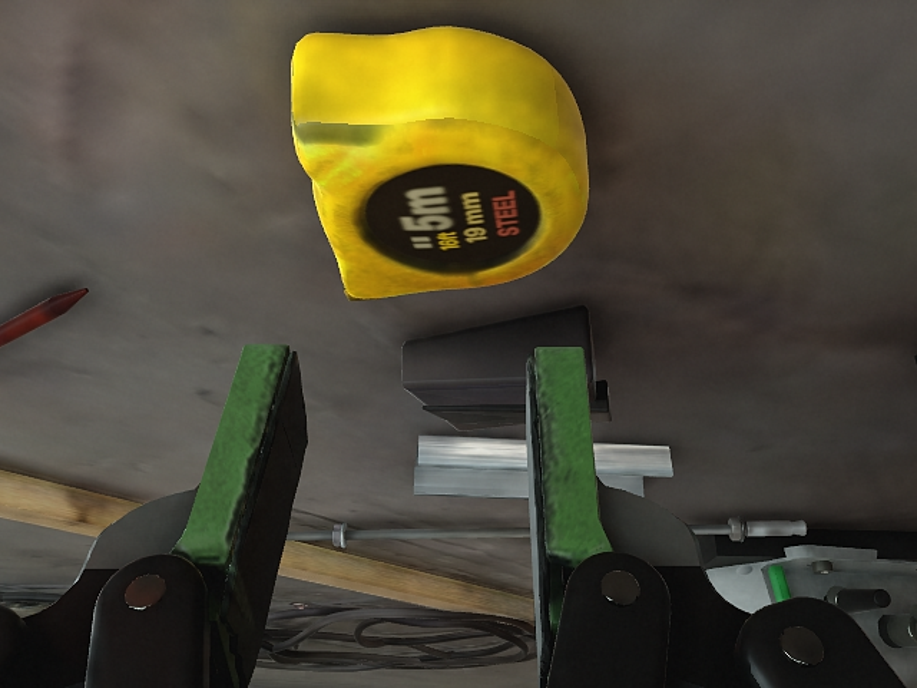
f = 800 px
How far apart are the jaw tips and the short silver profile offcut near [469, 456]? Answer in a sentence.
The short silver profile offcut near [469, 456] is located 26.1 cm from the end effector's fingertips.
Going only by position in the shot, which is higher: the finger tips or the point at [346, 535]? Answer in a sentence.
The finger tips are higher in the shot.
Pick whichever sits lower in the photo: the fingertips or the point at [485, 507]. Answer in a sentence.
The point at [485, 507] is lower in the photo.
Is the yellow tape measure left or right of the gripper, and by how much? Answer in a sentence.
The left/right gap between the gripper fingers and the yellow tape measure measures 0.4 cm to the right.
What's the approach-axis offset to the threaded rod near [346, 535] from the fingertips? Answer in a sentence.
The threaded rod near [346, 535] lies ahead of the gripper tips, along the gripper axis, by 21.5 cm.
